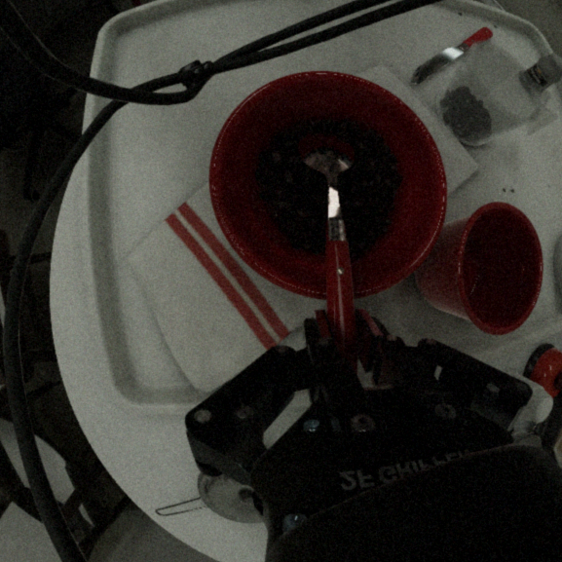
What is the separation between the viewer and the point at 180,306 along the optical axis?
0.232 metres

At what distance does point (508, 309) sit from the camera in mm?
174

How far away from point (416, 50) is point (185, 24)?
26.4 cm

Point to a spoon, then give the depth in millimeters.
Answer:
(330,163), 173 millimeters

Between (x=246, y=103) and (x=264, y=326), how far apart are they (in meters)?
0.171

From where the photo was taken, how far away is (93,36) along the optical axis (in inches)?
35.59

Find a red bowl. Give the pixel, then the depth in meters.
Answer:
[227,162], 0.178 meters

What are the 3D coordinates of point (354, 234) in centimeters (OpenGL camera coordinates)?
(5.8, 3.7, -22.0)

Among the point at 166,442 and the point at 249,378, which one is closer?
the point at 249,378

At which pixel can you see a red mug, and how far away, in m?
(472, 268), 0.231 m

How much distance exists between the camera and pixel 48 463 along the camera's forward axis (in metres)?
0.617

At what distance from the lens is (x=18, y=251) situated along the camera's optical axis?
0.060 meters

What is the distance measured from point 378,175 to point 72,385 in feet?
1.236

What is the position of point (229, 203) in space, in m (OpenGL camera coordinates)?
(-0.034, 0.051, -0.180)

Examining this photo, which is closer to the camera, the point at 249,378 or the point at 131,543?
the point at 249,378

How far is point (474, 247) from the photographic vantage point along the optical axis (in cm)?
23.0

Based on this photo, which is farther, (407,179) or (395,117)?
(407,179)

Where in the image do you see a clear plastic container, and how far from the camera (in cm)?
(487, 72), 17.3 cm

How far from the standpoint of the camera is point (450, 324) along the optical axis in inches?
9.29

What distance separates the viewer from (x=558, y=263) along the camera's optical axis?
220 mm

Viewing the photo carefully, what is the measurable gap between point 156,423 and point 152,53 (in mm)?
402
